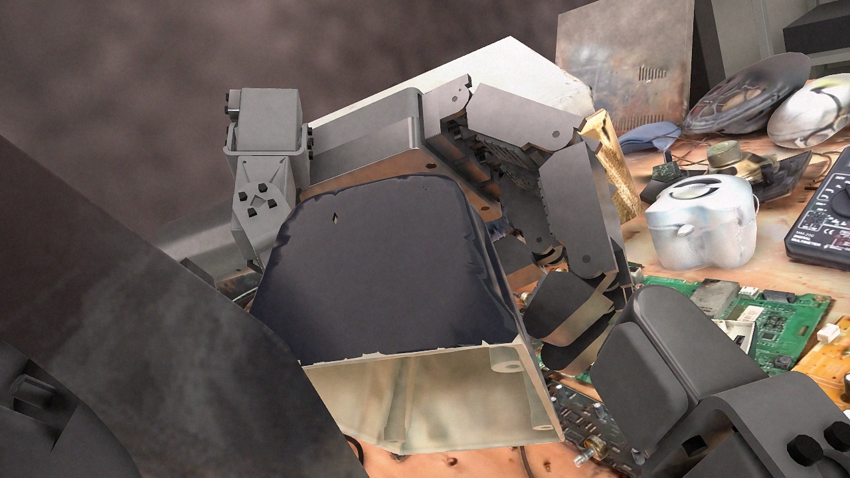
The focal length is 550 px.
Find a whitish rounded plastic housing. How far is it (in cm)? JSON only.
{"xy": [685, 208], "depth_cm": 52.8}
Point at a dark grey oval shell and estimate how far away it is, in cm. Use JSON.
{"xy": [741, 103], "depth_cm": 79.2}
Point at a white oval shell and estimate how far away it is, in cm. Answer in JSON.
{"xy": [817, 103], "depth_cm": 68.3}
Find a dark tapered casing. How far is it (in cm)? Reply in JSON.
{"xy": [413, 263], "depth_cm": 12.3}
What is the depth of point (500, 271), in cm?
13.5
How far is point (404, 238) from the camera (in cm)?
12.8
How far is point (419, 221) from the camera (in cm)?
13.0
